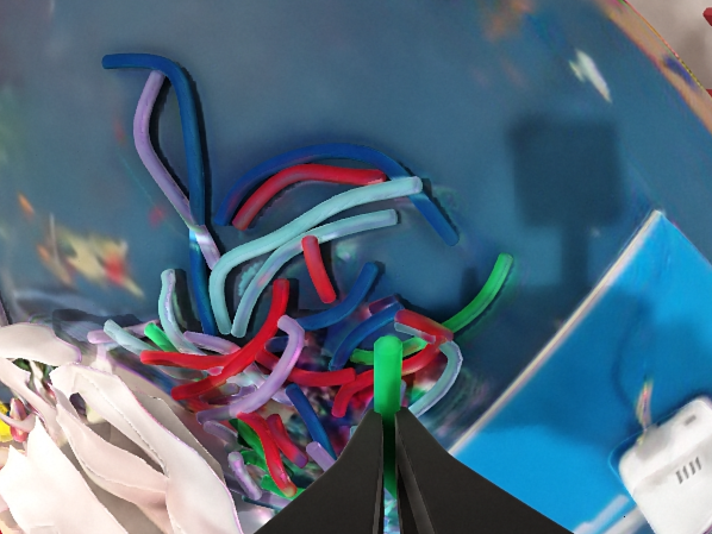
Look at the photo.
* **camera range to the pale teal pipe cleaner seen at (241, 326):** 20 centimeters.
* **camera range to the green pipe cleaner seen at (493, 288):** 19 centimeters.
* **camera range to the surface at (187, 481):** 17 centimeters.
* **camera range to the surface at (639, 11):** 86 centimeters.
* **camera range to the red pipe cleaner seen at (260, 196):** 18 centimeters.
* **camera range to the light purple pipe cleaner seen at (144, 107):** 16 centimeters.
